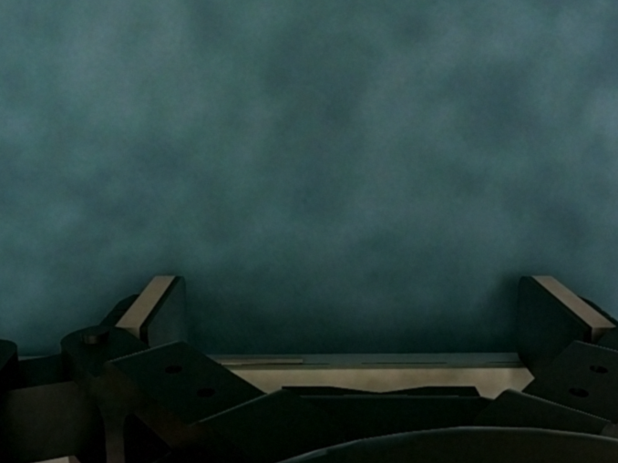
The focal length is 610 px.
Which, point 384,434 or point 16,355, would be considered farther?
point 16,355

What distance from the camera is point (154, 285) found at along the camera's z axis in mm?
146

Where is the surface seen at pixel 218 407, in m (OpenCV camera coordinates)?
(-0.012, 0.022, 0.080)

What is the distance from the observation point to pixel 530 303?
0.151 meters

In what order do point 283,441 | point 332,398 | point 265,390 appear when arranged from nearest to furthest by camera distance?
point 283,441 < point 332,398 < point 265,390

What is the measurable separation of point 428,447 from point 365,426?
53 mm

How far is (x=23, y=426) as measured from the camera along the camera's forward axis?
10.7cm

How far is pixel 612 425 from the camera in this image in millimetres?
74

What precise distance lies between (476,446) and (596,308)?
0.122 m

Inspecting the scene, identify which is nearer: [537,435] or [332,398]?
[537,435]

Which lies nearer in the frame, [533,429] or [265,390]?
[533,429]

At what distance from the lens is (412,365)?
155 millimetres

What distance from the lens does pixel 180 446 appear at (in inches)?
3.07

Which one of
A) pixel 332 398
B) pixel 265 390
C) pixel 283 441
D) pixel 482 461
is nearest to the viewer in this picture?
pixel 482 461

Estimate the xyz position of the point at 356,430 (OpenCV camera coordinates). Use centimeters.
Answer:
(0.7, 2.7, 8.6)

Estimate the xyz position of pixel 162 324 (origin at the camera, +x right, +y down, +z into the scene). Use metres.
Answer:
(-0.032, 0.020, 0.134)

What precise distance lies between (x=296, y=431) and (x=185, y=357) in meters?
0.030

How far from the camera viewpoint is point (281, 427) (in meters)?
0.071

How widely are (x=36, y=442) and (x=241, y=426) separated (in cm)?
5.6

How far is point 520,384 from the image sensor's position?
0.155m

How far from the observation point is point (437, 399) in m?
0.094

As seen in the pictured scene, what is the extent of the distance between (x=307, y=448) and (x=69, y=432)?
0.203 feet
